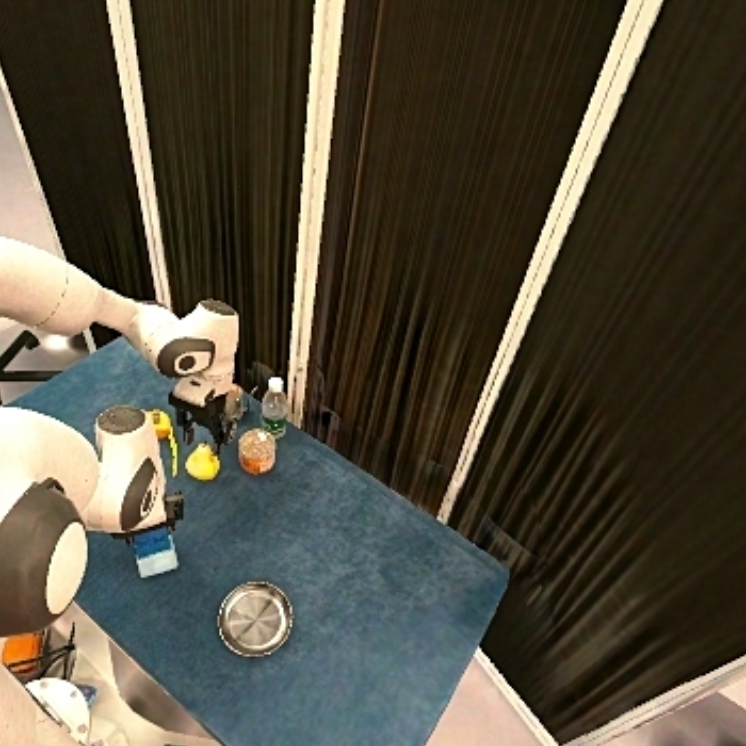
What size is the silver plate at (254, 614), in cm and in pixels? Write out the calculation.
Real span: about 13.9 cm
Opposite edges: (217, 619), (292, 619)
Apparent span = 292 - 217 = 75 px
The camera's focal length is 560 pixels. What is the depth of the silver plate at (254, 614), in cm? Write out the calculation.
Distance = focal length * real span / apparent span = 560 * 13.9 / 75 = 103.8 cm
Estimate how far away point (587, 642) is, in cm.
124.0
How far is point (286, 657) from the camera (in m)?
1.02
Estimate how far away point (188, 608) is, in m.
1.06
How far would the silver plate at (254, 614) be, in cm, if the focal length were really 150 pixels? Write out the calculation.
Distance = focal length * real span / apparent span = 150 * 13.9 / 75 = 27.8 cm
